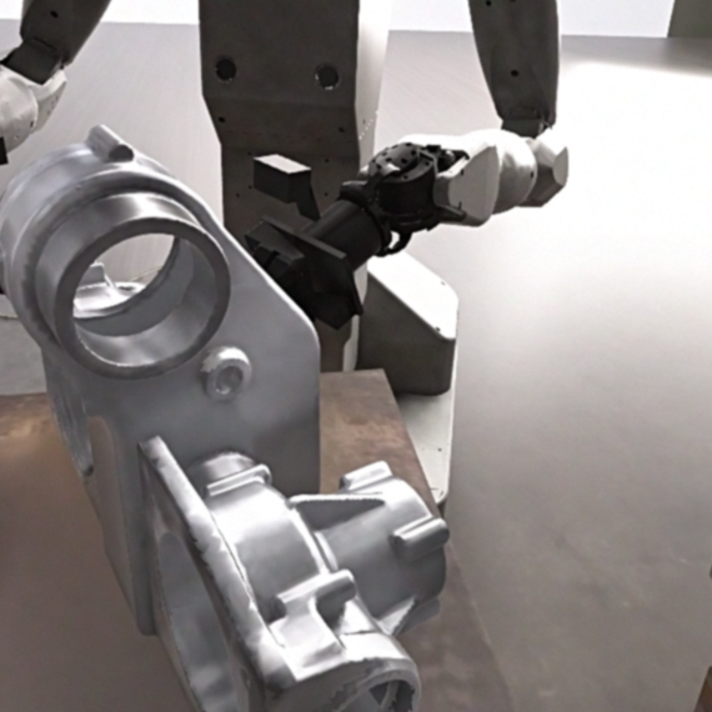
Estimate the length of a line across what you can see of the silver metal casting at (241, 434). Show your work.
Real size ≈ 18.9 cm
Opposite edges: (98, 520), (319, 388)
Size in the image = √((319 - 98)² + (520 - 388)²) = 257 px
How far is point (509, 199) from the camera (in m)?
0.84
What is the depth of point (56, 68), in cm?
109.5
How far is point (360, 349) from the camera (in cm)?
122.2
